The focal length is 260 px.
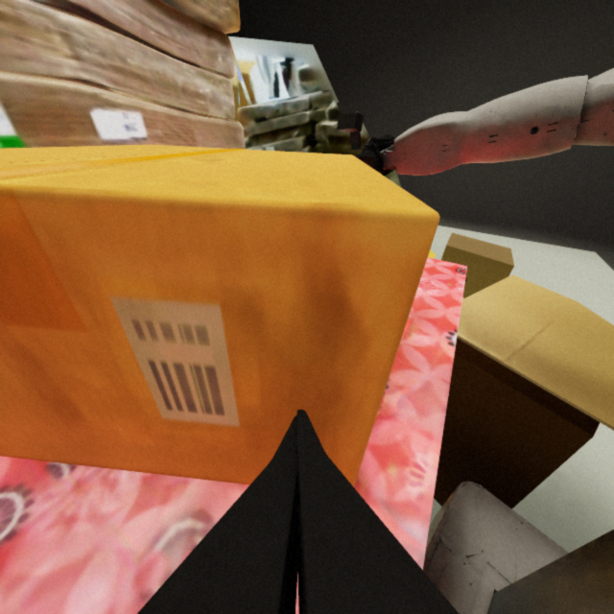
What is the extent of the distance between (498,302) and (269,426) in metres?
0.848

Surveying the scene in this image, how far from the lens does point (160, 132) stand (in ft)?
1.963

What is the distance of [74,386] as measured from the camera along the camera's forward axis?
0.163 m

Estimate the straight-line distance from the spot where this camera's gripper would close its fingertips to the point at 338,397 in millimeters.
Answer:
47

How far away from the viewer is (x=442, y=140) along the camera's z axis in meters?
0.485

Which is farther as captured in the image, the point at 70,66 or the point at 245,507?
the point at 70,66

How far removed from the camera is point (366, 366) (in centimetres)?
13.3

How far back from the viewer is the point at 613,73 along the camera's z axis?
363 millimetres

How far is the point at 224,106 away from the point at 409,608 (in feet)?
3.077

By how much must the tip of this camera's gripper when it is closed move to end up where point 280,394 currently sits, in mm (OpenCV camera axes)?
(-13, 3, 45)

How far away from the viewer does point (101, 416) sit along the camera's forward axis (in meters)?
0.180

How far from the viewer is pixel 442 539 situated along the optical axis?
1.942 ft

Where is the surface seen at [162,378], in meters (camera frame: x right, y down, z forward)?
(-0.085, 0.042, 0.152)

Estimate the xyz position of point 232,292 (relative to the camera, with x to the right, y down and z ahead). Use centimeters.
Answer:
(-3.3, -0.7, 11.5)

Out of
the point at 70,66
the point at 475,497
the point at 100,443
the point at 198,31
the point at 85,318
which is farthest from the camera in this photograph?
the point at 475,497

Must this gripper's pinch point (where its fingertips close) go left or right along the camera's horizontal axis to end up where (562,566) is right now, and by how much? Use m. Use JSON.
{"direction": "right", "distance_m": 0.379}

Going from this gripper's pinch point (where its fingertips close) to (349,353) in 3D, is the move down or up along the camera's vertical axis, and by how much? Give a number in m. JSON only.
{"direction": "up", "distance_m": 0.025}

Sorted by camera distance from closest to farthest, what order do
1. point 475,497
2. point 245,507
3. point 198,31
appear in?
point 245,507 < point 198,31 < point 475,497

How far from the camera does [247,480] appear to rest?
214mm

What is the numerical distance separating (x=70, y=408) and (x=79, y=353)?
6.3cm

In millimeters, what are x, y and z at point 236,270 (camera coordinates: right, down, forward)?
(-30, -16, 109)

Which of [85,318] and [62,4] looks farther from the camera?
[62,4]

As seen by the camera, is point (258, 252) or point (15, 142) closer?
point (258, 252)

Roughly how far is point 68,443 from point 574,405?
0.729m

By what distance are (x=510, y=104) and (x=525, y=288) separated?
0.660m

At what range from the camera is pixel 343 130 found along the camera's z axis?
49.8cm

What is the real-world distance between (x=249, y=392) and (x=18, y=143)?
1.975ft
